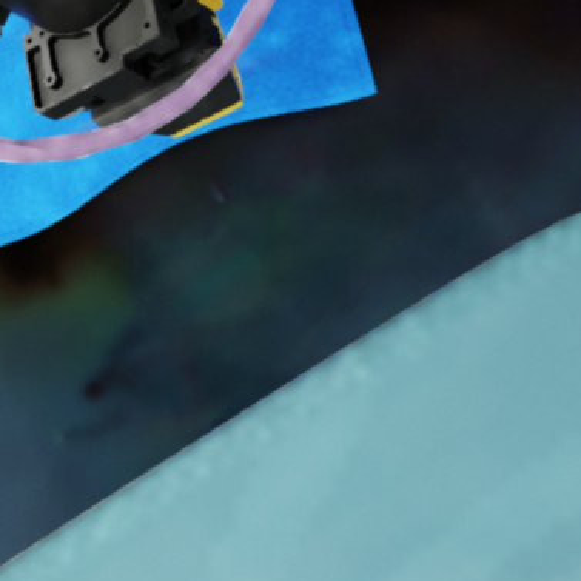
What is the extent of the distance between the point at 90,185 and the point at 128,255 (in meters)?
0.04

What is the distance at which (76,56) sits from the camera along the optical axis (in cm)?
45.4

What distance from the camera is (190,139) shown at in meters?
0.58

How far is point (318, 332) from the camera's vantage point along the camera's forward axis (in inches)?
21.32

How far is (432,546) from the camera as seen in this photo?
0.976 feet

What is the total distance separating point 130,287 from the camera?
565 mm

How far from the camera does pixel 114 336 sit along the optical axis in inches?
22.04

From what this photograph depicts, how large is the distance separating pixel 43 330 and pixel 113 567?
0.27m

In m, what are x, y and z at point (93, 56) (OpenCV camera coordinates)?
(-0.071, -0.084, 0.445)

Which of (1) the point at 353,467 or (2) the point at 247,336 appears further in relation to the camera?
(2) the point at 247,336

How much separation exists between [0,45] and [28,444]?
0.653ft

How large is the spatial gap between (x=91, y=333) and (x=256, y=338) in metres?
0.08

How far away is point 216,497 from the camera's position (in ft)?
1.02

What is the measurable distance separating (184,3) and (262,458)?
19.9 cm

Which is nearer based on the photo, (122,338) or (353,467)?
(353,467)

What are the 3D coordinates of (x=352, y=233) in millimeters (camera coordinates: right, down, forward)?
(27, -25, 553)

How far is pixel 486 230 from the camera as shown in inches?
21.36

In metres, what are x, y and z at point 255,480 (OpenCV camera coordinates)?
(-0.009, 0.046, 0.310)

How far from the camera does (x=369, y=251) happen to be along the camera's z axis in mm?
549

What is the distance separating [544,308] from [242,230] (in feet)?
0.88
